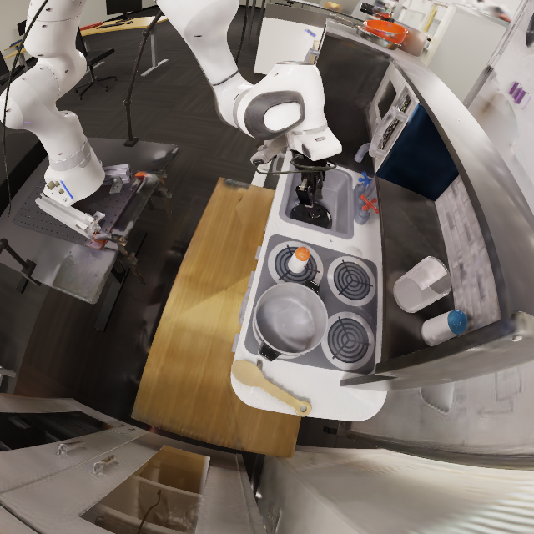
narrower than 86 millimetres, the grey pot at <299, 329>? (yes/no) No.
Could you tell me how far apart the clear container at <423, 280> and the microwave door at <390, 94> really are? ~418 millimetres.
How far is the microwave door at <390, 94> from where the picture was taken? ~415 millimetres.
